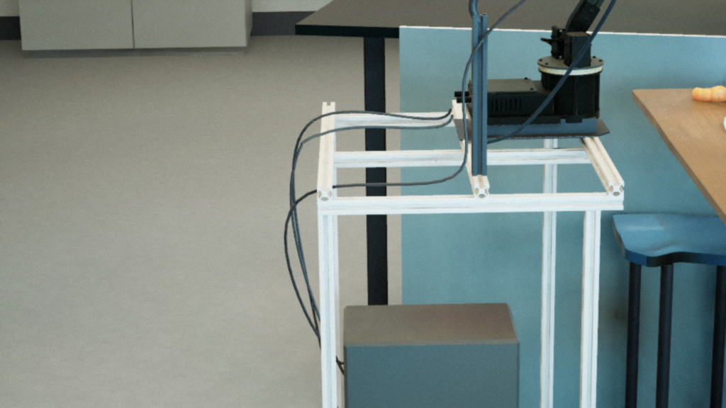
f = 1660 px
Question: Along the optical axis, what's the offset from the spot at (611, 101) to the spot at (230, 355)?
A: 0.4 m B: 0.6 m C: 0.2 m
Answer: B

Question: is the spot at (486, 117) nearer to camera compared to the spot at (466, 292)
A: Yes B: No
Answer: A

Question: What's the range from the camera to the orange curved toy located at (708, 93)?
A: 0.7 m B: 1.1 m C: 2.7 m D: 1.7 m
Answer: C

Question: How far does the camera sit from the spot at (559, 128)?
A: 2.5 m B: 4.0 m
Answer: A

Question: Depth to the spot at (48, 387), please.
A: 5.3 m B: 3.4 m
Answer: B

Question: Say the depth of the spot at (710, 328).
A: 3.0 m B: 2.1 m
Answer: A

